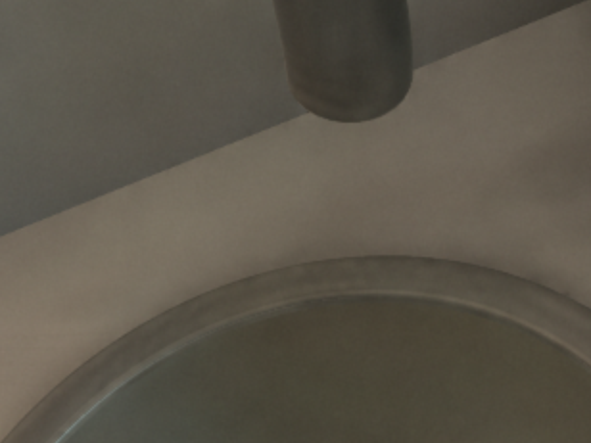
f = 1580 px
What's the distance from my viewpoint to pixel 169,150? Measure in mm.
367
depth of pixel 430,407
Measure in mm.
345
What is the distance between the camera and pixel 81,50? Measure in mm.
338
What's the range from the camera to pixel 572,380? Measure in mm.
316
